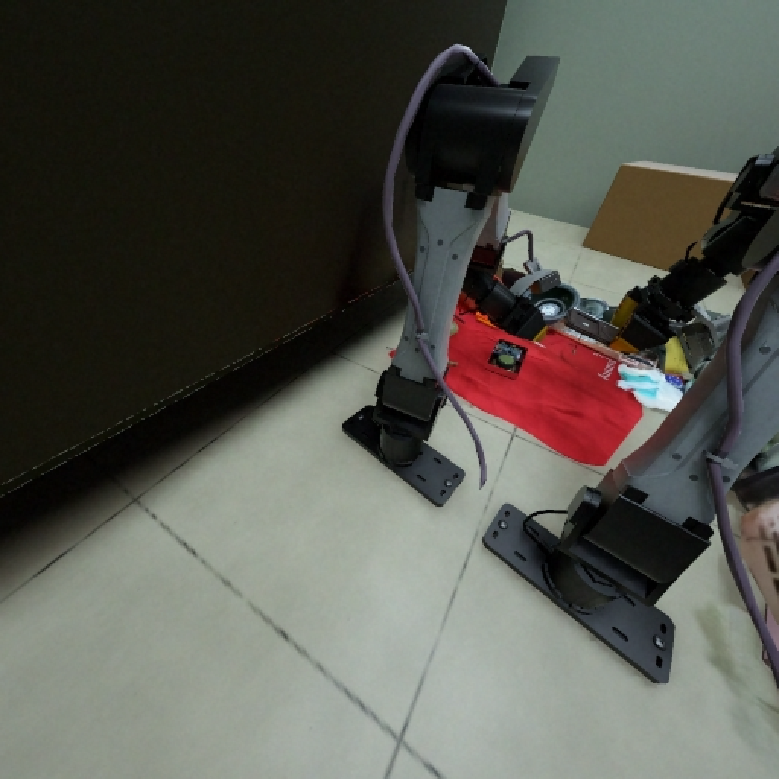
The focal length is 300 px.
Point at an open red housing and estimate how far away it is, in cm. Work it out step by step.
Location: (510, 349)
Edges: (491, 353), (522, 365)
Apparent size = √((522 - 491)² + (365 - 353)²) = 33 px
Real size ≈ 7.0 cm
Distance = focal length · real size / apparent size = 300 · 7.0 / 33 = 63.6 cm
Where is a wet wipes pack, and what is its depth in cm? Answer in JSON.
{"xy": [642, 382], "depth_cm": 62.0}
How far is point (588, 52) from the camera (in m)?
1.279
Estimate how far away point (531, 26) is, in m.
1.349
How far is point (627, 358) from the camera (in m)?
0.679
